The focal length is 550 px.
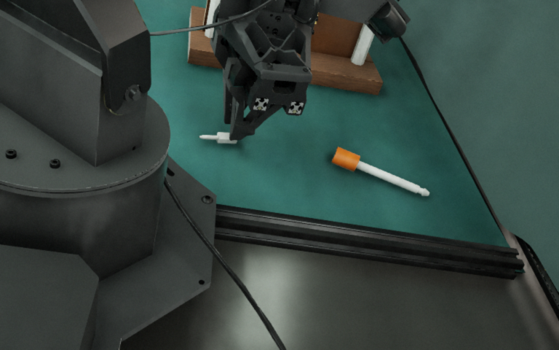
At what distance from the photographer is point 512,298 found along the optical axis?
18.10 inches

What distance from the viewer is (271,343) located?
36.7 centimetres

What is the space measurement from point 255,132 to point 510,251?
0.262 metres

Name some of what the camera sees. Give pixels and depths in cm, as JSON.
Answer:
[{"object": "pin", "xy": [223, 135], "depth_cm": 51.9}, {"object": "orange capped rod", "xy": [343, 156], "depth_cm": 53.3}]

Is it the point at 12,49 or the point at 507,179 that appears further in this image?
the point at 507,179

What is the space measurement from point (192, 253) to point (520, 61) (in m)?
0.398

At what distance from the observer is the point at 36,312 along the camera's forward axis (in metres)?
0.251

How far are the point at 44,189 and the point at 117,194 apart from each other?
0.127ft

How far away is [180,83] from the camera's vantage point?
59.2 centimetres

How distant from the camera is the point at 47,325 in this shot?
248 mm

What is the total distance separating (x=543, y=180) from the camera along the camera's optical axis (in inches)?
19.35

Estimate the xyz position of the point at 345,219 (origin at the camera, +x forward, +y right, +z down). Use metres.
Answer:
(0.481, 0.058, 0.039)

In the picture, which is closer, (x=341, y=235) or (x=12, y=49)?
(x=12, y=49)

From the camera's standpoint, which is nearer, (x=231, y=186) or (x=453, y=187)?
(x=231, y=186)

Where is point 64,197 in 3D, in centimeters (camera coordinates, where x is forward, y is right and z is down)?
(27.6, -10.8, 1.2)

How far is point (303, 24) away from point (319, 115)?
17.2cm

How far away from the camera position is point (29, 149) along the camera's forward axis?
0.949 feet

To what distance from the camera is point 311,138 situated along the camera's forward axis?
0.571 meters
